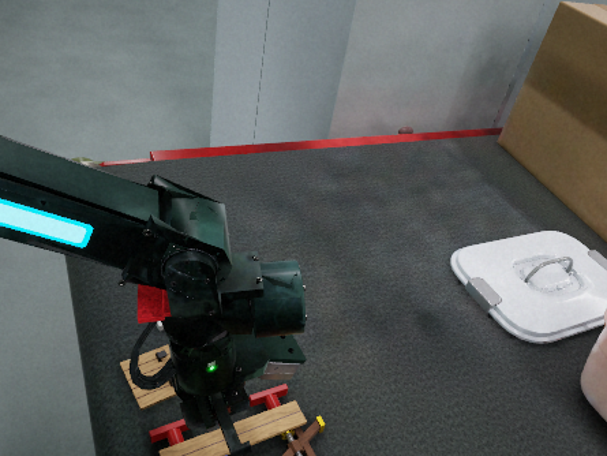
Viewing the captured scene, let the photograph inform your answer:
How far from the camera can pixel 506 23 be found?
135.8 cm

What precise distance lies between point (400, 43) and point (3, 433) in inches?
55.12

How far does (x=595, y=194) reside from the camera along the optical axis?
1.078m

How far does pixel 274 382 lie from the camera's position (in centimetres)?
68.0

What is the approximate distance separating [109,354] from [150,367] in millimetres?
61

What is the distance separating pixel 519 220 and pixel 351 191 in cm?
35.1

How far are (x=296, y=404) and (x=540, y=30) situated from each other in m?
1.255

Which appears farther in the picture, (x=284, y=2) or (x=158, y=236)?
(x=284, y=2)

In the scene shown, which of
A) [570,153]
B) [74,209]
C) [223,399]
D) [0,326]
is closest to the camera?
[74,209]

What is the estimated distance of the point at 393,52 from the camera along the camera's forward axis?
127.5cm

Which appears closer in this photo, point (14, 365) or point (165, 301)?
point (165, 301)

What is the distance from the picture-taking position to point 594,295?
88.6 cm

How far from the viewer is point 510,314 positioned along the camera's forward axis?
0.821m

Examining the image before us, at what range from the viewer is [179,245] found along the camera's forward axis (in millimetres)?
366

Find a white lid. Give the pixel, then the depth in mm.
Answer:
(540, 280), 899 mm

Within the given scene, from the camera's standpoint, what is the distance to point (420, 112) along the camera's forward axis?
4.689 ft

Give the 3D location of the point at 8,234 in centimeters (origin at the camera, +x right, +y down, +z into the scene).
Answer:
(-18.6, 0.4, 34.2)

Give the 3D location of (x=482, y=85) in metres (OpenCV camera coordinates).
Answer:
(0.490, -0.390, 1.457)
